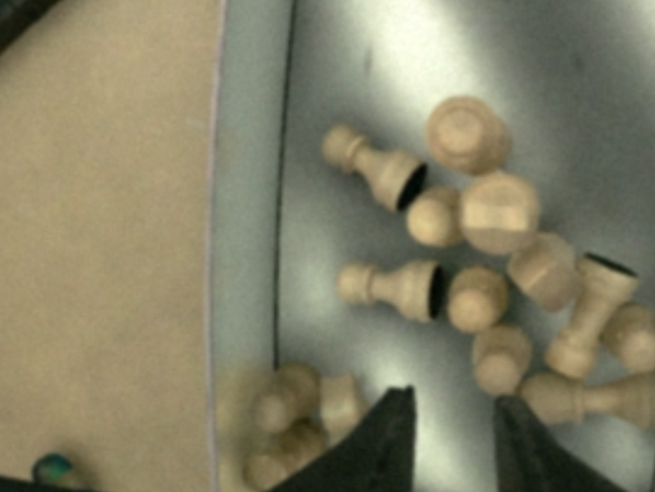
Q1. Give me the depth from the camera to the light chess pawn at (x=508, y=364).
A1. around 15.7 cm

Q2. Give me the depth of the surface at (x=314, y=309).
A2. around 19.9 cm

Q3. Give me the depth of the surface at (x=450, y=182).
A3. around 18.4 cm

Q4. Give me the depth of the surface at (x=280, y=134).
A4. around 19.6 cm

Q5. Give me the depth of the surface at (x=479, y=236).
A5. around 13.7 cm

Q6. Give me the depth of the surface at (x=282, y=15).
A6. around 18.6 cm

